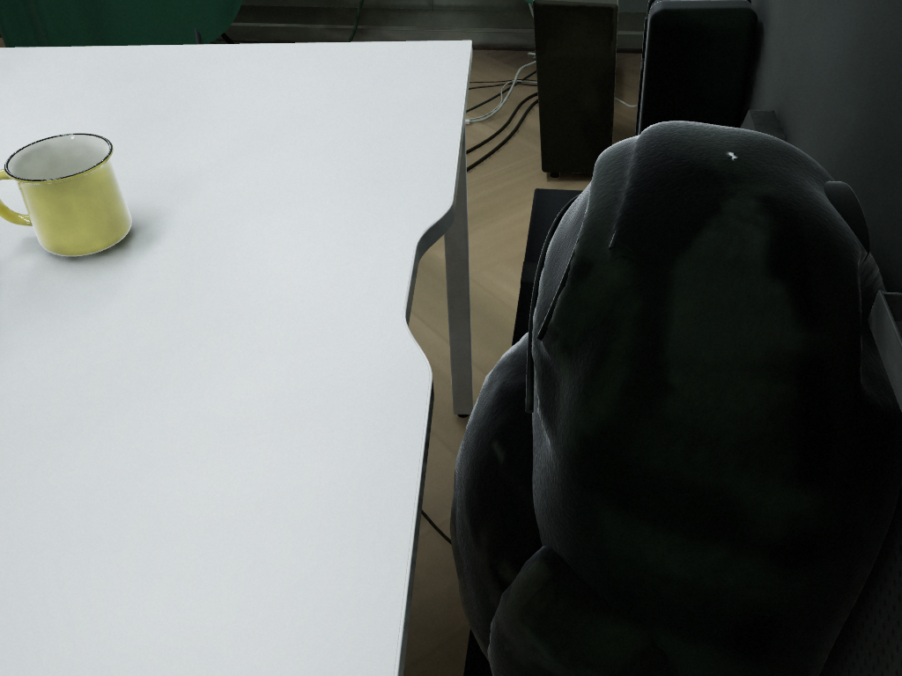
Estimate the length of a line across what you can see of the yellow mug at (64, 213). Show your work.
Actual size: about 12.1 cm
Edge pixels: (45, 138), (75, 256)
Size in the image = sqrt((75 - 45)^2 + (256 - 138)^2) = 122 px
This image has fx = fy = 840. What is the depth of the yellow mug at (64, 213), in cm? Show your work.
Distance from the camera = focal length * actual size / size in the image = 840 * 12.1 / 122 = 83.3 cm
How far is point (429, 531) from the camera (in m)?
1.435
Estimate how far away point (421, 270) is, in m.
2.041
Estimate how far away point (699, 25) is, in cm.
94.6
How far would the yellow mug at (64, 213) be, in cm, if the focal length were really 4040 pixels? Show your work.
Distance from the camera = focal length * actual size / size in the image = 4040 * 12.1 / 122 = 400.7 cm
